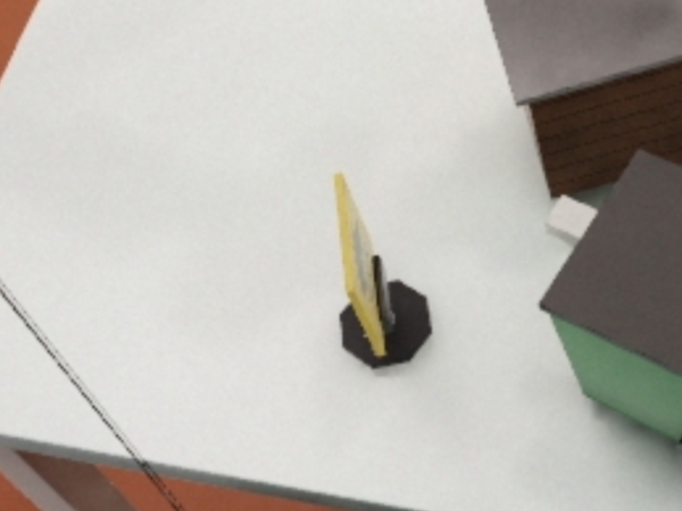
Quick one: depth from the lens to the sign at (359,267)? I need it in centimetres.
89.4
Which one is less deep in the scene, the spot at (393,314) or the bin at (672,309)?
bin at (672,309)
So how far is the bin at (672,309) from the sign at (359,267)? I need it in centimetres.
18.8
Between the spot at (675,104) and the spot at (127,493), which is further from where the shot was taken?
spot at (127,493)
